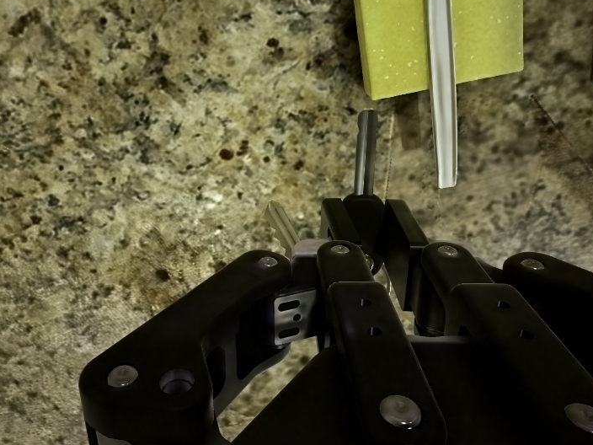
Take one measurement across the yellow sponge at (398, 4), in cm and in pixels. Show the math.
Physical size: about 3.1 cm
Edges: (354, 10), (425, 1)
Apparent size = sqrt((425 - 354)^2 + (10 - 1)^2) = 72 px
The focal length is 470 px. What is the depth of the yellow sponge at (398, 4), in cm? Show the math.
Distance from the camera = focal length * physical size / apparent size = 470 * 3.1 / 72 = 20.2 cm
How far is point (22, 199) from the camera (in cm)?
28.0
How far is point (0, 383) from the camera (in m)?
0.335
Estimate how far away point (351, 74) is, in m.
0.240
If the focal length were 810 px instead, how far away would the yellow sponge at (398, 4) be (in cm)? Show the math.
Distance from the camera = focal length * physical size / apparent size = 810 * 3.1 / 72 = 34.9 cm
